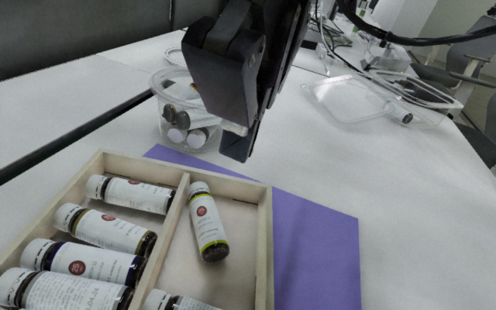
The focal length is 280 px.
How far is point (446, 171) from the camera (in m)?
0.462
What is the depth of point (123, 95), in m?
0.428
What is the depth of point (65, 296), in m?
0.168
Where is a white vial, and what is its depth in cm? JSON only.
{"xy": [144, 193], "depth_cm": 24.7}
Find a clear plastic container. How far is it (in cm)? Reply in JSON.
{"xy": [359, 95], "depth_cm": 57.0}
